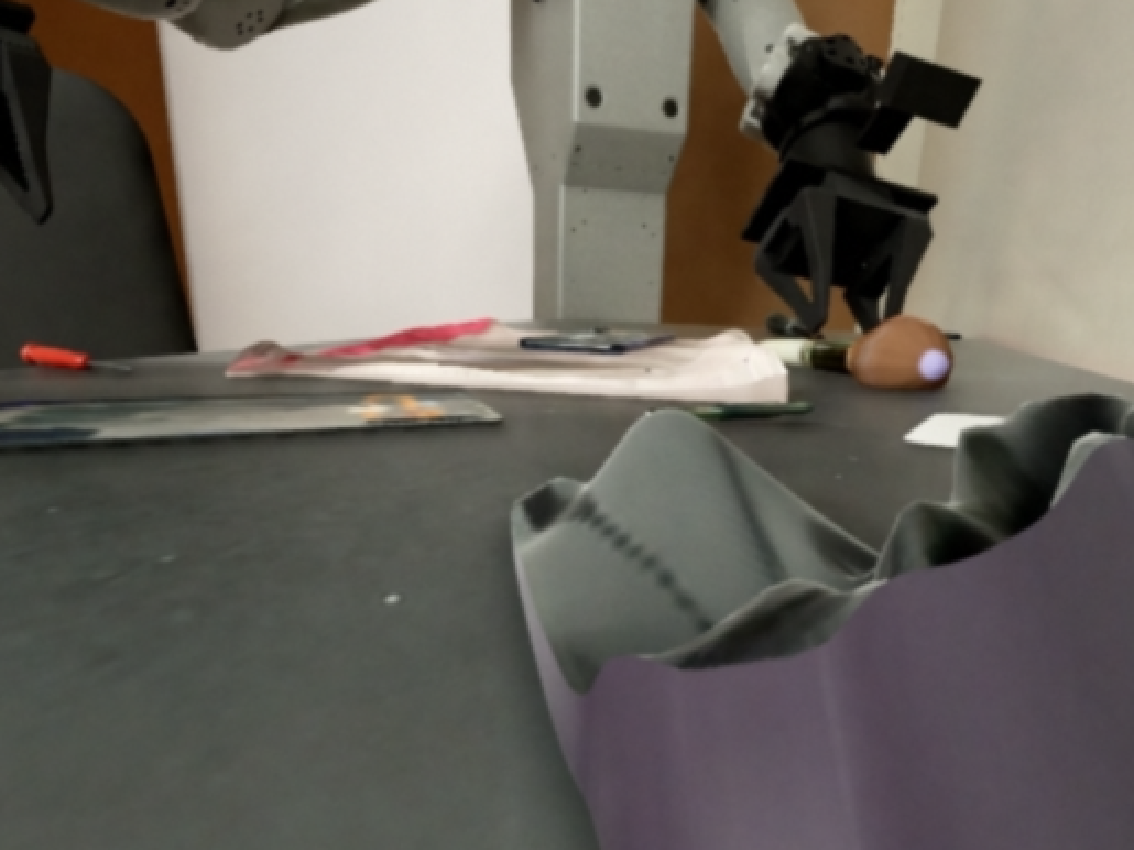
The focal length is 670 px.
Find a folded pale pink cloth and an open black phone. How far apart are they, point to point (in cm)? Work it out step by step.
Folded pale pink cloth: at (743, 366), depth ≈ 28.5 cm
Open black phone: at (544, 342), depth ≈ 43.9 cm
Difference across the image ≈ 10.6 cm
Depth difference = 43.9 - 28.5 = 15.4 cm
Distance = √(difference across the image² + depth difference²) = √(10.6² + 15.4²) = 18.7 cm
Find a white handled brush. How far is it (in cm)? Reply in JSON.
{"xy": [897, 366], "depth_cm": 33.0}
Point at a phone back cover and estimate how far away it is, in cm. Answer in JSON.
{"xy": [459, 404], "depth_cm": 25.1}
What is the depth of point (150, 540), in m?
0.116
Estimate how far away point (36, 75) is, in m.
0.334
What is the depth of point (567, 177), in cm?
99.6
